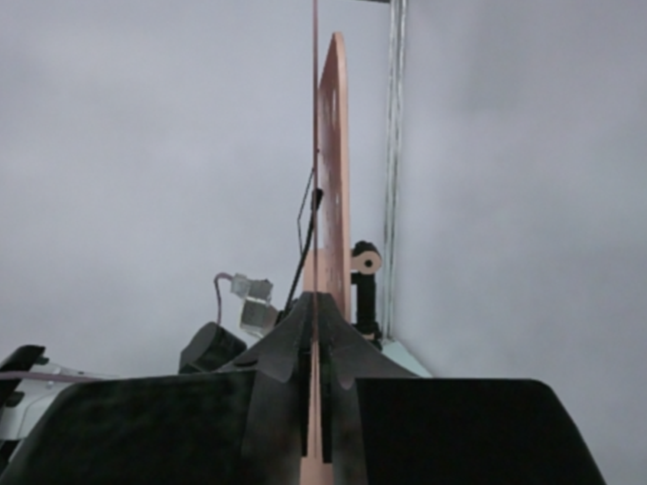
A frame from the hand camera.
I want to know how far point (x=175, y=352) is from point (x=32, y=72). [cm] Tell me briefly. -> Approximately 61 cm.
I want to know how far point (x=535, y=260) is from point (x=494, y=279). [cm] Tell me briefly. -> Approximately 10 cm.
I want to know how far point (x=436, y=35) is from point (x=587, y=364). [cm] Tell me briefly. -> Approximately 67 cm.
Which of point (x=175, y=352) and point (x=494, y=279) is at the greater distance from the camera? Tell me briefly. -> It would be point (x=175, y=352).
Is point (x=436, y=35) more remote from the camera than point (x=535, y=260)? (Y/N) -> Y
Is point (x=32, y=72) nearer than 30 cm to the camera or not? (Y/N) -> N
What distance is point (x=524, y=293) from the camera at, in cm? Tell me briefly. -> 56 cm.
